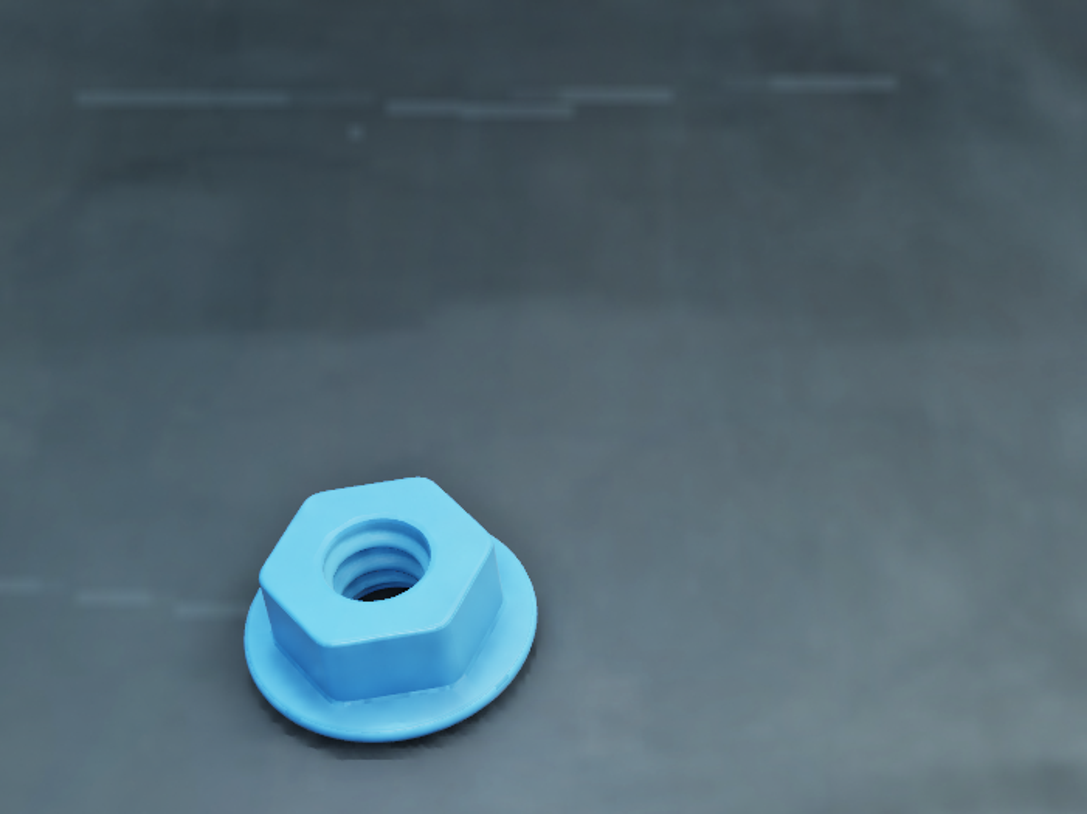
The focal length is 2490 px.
teleop here, will the blue toy seen at (341, 693) fit between the pads at 7 cm open? (Y/N)
Y

How far is the blue toy seen at (341, 693) from me, looking through this camera?
28.2 cm

